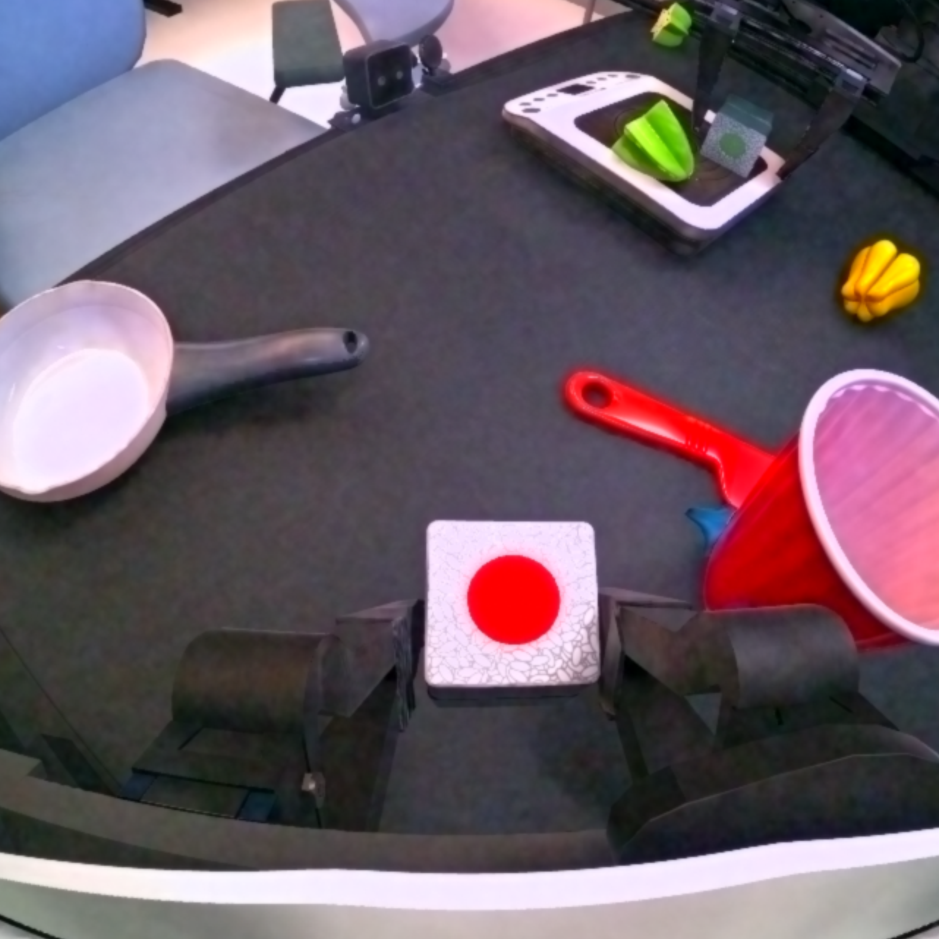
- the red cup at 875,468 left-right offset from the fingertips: 6 inches right
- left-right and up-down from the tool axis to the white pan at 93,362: 8 inches left, then 3 inches up
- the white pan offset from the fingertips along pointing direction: 5 inches
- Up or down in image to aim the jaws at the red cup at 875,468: up
